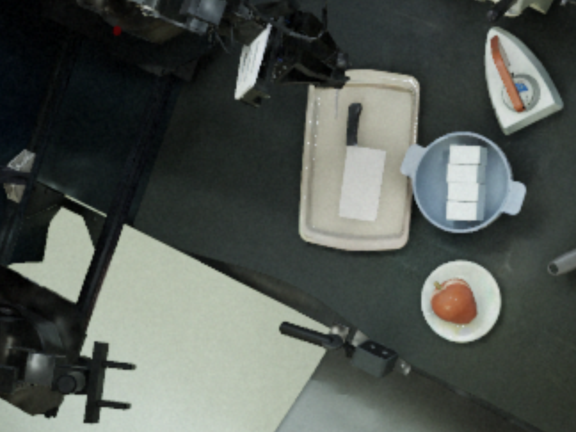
**Question:** Figure out whether the surface at (x=546, y=194) or the surface at (x=102, y=123) is nearer the camera.
a: the surface at (x=102, y=123)
b: the surface at (x=546, y=194)
**Answer:** b

**Question:** Please tell me the depth of the tray @ (x=390, y=132) as seen from the camera.
a: 6.9 feet
b: 4.7 feet
**Answer:** b

**Question:** Does the cleaver @ (x=368, y=176) lie beyond 7 feet of the camera?
a: No
b: Yes
**Answer:** a

**Question:** Compute the depth of the toy iron @ (x=520, y=72) in camera coordinates.
a: 7.5 feet
b: 4.4 feet
**Answer:** b

**Question:** Judge whether the light blue pot @ (x=431, y=157) lies more than 2 feet away from the camera.
a: No
b: Yes
**Answer:** b

